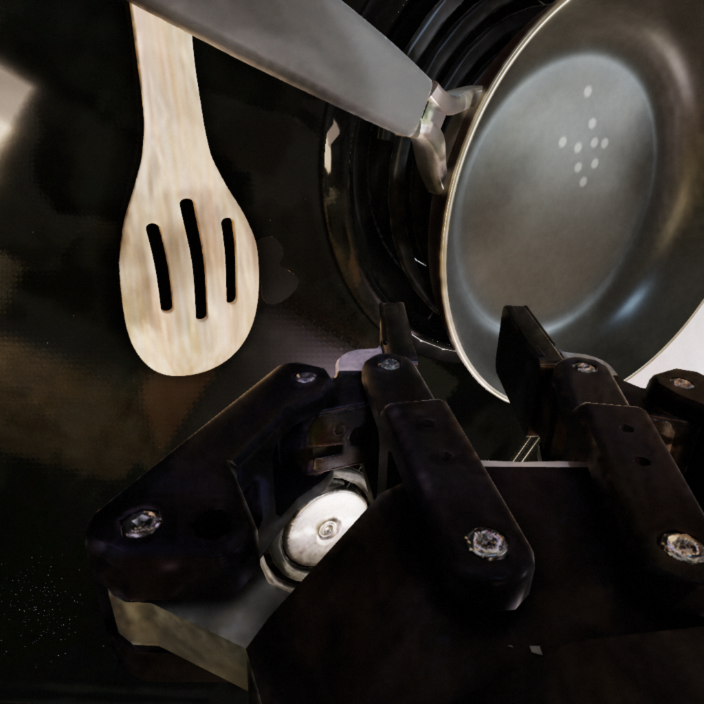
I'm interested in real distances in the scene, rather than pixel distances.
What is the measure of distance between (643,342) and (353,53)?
26.9 centimetres

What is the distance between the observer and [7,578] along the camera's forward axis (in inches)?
10.64

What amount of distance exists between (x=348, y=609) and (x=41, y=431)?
22.4 cm

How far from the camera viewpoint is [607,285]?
0.35 m

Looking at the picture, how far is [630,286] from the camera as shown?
35.5cm

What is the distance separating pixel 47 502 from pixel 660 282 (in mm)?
360

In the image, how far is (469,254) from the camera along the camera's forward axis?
0.963 feet

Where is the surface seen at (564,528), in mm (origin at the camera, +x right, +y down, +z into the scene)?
(31, 26, 84)

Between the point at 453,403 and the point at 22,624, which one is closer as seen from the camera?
the point at 22,624

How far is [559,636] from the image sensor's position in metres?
0.07

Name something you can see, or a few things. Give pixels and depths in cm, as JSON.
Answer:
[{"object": "wooden spatula", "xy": [177, 330], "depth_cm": 24.6}, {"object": "stove burner coil", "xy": [423, 292], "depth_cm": 29.5}]

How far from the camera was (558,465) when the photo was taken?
9.9 centimetres

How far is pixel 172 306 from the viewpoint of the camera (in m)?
0.24

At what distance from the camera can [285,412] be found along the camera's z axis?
108 millimetres

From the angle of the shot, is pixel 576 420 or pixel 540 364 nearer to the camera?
pixel 576 420

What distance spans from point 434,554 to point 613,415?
0.05 metres

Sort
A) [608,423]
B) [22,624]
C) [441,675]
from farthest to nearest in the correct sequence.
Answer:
[22,624], [608,423], [441,675]

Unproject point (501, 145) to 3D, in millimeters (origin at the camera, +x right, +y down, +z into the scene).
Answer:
(72, -100, 276)
